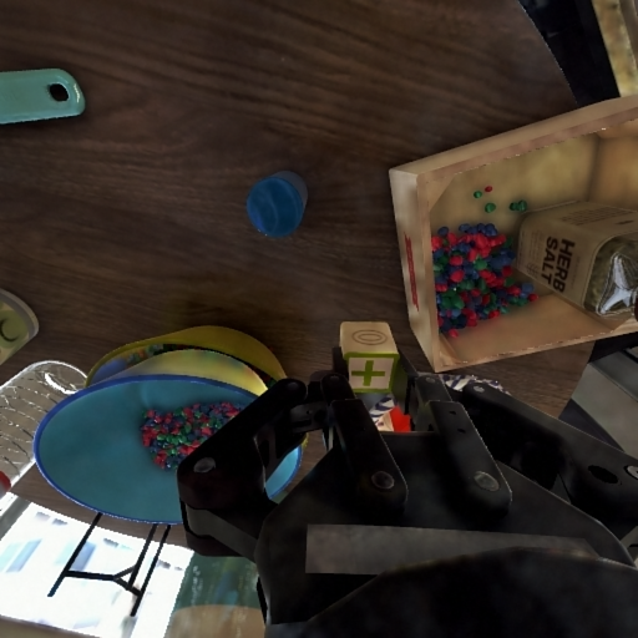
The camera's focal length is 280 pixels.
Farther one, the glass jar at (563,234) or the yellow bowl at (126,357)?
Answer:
yellow bowl
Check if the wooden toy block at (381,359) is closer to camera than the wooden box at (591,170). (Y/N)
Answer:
Y
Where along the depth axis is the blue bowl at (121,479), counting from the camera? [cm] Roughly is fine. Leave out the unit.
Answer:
23
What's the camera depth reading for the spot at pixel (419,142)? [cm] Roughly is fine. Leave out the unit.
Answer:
18
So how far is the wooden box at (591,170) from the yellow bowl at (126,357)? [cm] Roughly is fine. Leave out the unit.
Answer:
35
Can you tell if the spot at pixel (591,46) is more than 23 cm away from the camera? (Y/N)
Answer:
Y
